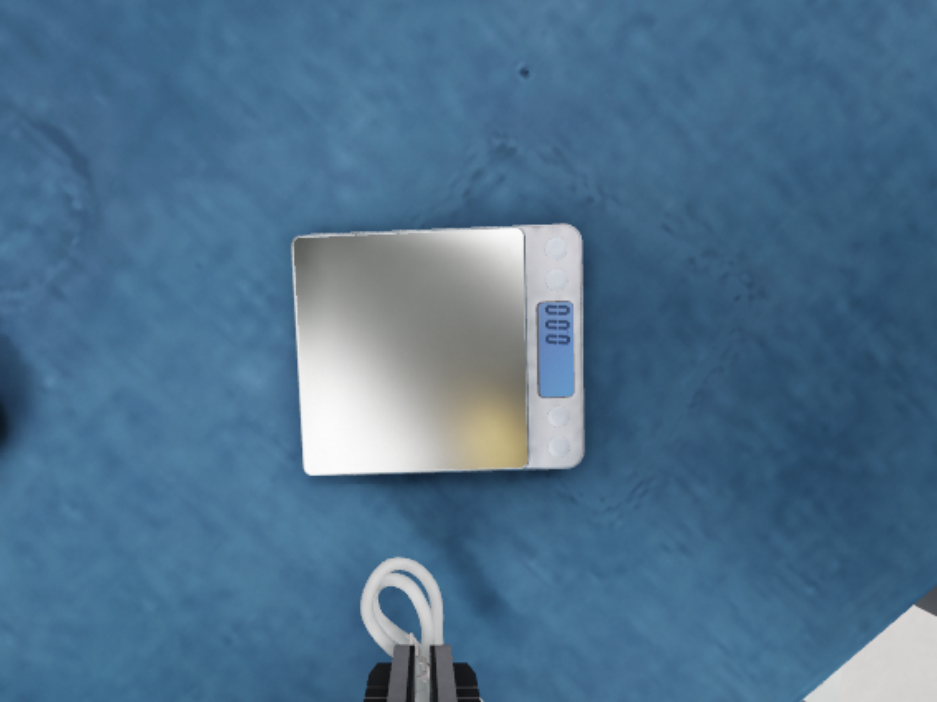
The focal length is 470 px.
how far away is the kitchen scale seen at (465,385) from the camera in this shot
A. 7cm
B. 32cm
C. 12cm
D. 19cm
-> D. 19cm
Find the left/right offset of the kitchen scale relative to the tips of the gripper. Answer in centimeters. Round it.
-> Right by 2cm.
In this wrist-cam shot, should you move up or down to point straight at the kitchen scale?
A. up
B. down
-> A. up
